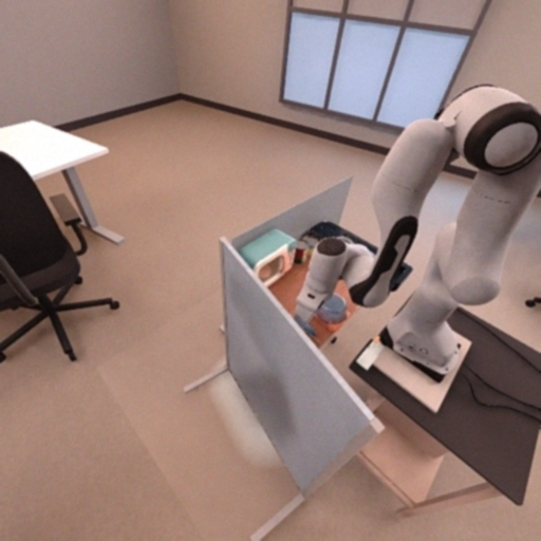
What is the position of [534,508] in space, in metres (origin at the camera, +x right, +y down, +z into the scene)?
(1.154, 1.043, 1.243)

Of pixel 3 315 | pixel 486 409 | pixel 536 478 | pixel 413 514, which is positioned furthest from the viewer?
pixel 3 315

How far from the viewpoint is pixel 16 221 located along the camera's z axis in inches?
41.43

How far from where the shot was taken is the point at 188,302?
6.195 ft

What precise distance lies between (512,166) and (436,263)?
33.5 centimetres

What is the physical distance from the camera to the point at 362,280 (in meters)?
0.684

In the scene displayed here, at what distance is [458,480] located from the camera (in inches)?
51.03

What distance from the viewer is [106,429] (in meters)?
1.328

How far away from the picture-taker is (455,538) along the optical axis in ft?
3.783

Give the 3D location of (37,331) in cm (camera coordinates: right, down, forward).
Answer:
(-135.7, 35.4, 165.5)

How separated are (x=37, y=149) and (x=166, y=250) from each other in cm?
96.9

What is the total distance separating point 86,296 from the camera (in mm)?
1859

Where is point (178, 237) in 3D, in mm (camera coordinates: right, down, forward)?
(-768, -276, 2359)

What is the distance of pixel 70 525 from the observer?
1.090m

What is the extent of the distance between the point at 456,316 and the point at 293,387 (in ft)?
2.225

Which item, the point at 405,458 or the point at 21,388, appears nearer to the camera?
the point at 405,458

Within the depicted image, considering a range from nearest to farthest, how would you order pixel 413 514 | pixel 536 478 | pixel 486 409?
pixel 486 409
pixel 413 514
pixel 536 478

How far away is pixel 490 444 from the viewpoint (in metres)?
0.752

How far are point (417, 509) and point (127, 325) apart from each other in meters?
1.660

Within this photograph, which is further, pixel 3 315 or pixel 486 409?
pixel 3 315

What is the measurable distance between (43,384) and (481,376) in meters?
1.917

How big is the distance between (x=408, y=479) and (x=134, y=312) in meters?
1.662
